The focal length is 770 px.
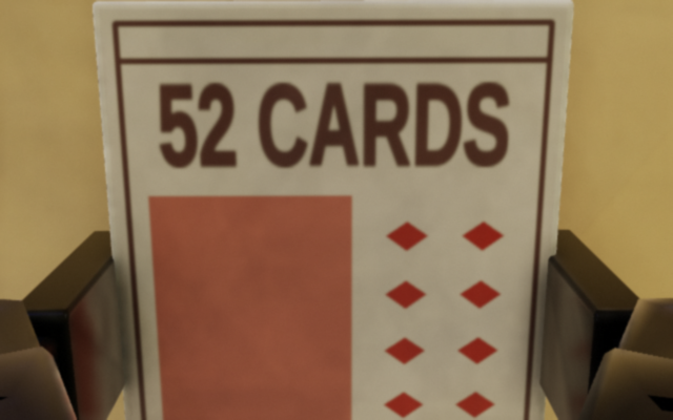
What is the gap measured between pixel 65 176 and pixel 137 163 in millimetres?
87

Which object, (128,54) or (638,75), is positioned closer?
(128,54)

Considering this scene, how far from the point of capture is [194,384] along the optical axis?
117 mm

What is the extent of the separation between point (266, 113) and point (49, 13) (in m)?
0.096

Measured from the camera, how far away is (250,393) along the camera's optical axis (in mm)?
117

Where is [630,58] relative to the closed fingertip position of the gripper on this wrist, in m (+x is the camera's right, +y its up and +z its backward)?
(0.068, 0.047, -0.042)

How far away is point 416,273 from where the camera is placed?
0.369 ft

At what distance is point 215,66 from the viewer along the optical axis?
0.344 ft

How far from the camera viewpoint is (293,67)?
4.13 inches

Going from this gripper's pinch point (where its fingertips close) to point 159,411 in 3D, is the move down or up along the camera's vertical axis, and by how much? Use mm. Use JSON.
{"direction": "down", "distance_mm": 19}

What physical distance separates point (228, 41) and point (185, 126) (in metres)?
0.013

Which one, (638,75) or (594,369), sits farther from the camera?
(638,75)

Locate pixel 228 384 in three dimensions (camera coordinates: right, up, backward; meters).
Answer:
(-0.016, -0.027, -0.117)

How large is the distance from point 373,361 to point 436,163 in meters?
0.032

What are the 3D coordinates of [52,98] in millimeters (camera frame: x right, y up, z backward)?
(-68, 27, -182)

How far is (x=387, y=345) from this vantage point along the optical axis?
0.115m

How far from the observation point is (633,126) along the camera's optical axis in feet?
0.595

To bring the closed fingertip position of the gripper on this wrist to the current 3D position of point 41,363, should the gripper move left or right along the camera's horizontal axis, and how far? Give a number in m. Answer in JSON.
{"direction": "left", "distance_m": 0.023}

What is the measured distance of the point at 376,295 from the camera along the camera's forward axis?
0.113m

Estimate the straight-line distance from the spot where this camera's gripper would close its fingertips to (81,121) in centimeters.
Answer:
8.4

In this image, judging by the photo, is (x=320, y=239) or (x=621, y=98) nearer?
(x=320, y=239)

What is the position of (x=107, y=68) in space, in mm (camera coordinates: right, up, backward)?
(-31, 19, -105)

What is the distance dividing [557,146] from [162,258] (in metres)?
0.059

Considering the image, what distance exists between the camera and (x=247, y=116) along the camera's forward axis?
0.107 metres
